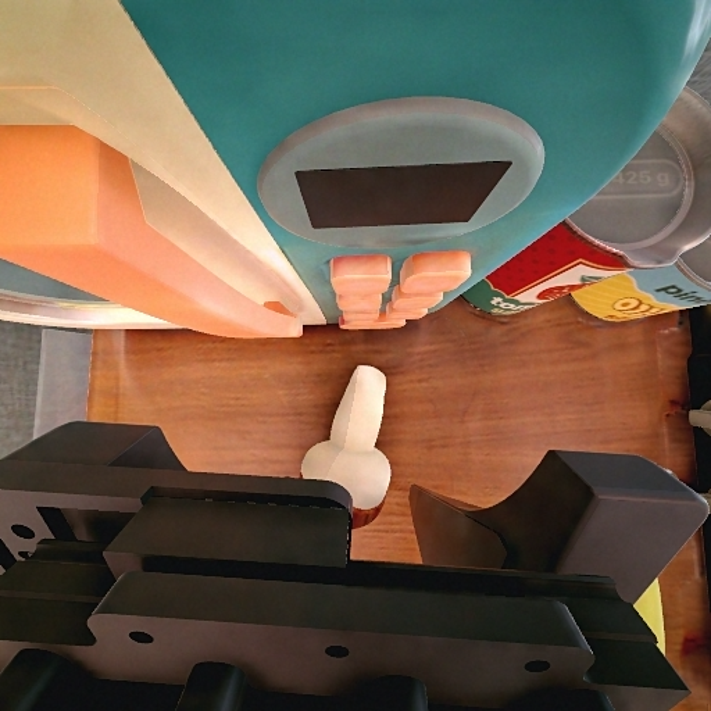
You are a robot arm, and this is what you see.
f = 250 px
Which would be closer to the fingertips, point <20, 363> or point <579, 303>? -> point <579, 303>
How far to the side of the end effector does point <397, 467> lie? Answer in cm. Leave out the unit. Count right as positive. -> 2.9
If we only count the gripper's forward direction, how far is point <397, 467> from the fingertips? Answer in cm. Leave out the unit. -> 1.5
